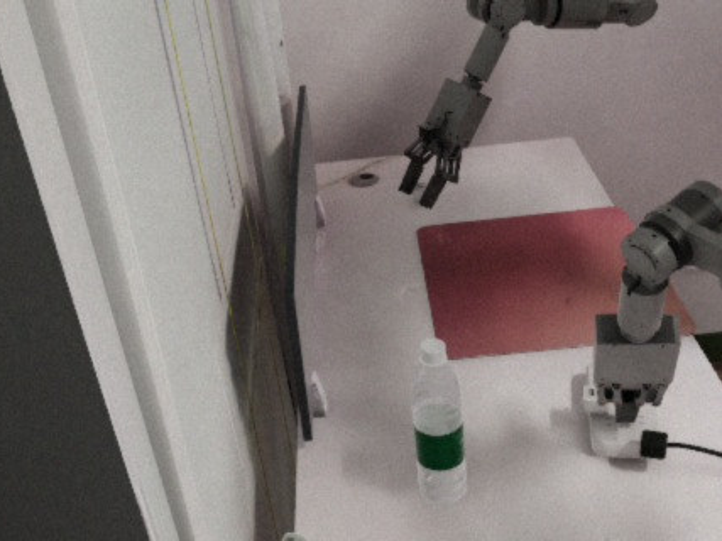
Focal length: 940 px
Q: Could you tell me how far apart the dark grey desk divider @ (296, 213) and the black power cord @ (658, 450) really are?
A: 0.58 meters
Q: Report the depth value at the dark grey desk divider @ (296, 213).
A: 1.36 meters
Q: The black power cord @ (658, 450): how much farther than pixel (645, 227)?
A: 0.21 meters
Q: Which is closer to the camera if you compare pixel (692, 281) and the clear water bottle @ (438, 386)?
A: the clear water bottle @ (438, 386)
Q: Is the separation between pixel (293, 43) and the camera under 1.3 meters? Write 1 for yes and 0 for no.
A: 0
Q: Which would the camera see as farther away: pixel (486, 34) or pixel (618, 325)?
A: pixel (486, 34)
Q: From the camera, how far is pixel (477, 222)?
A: 1.81 meters
